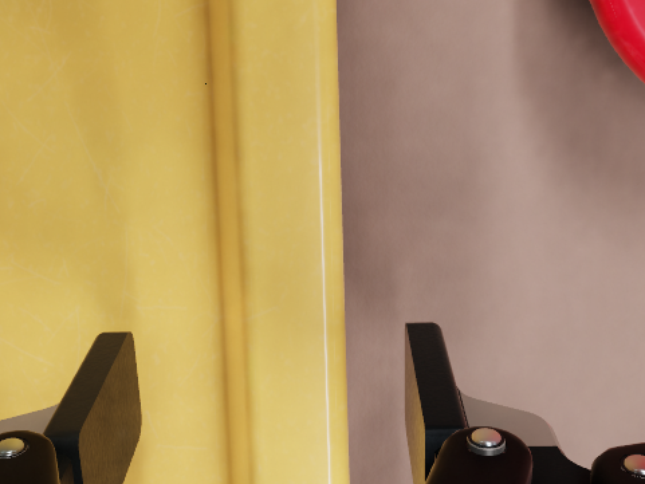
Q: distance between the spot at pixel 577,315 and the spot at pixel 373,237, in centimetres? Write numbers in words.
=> Five centimetres.
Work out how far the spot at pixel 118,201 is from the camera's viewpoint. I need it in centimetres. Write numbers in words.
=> Nineteen centimetres.
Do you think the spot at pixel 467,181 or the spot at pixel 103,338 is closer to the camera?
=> The spot at pixel 103,338.
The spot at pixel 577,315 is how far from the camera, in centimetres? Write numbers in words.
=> Nineteen centimetres.
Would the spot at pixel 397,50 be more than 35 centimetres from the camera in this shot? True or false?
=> False.
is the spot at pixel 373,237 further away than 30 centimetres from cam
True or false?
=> False.
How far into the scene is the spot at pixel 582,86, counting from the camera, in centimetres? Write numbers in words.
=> Eighteen centimetres.
